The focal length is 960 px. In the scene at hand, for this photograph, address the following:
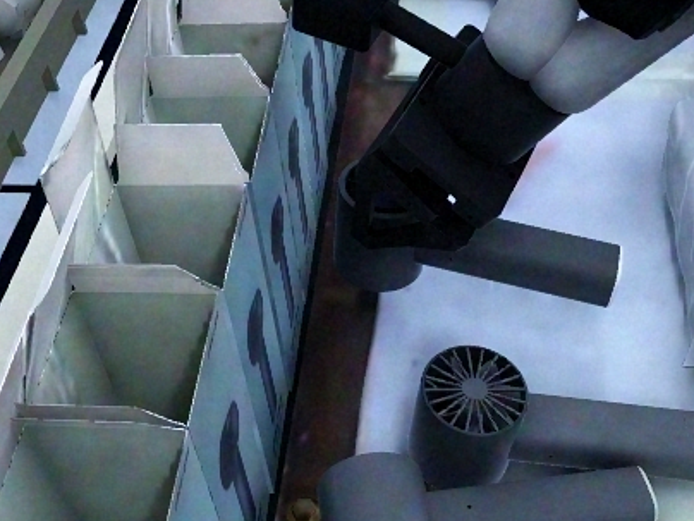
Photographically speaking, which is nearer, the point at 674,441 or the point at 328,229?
the point at 674,441

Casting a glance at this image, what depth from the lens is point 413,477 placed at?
0.48 meters

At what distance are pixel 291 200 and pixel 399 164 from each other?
13.7cm

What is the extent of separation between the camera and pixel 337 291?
2.089 feet

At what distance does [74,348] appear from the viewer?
432 mm

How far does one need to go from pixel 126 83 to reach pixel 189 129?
39 millimetres

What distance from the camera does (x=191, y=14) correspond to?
56.3cm

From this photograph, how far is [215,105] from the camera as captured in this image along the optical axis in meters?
0.52

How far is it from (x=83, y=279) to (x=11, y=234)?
0.31 m

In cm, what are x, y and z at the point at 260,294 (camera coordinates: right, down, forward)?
(-4.6, 1.8, 50.5)

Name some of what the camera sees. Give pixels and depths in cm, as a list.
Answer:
- blue carton [206,16]: 56.3 cm

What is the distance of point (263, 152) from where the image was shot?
0.50 metres

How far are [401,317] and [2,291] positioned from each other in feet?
0.90

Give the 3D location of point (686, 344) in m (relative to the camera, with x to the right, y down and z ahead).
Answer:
(0.202, 0.050, 0.584)

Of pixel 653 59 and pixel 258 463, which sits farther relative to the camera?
pixel 258 463

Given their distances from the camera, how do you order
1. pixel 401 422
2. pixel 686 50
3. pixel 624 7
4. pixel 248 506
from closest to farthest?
pixel 624 7, pixel 248 506, pixel 401 422, pixel 686 50

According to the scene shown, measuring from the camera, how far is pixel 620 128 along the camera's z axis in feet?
2.36

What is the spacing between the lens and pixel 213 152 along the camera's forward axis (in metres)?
0.46
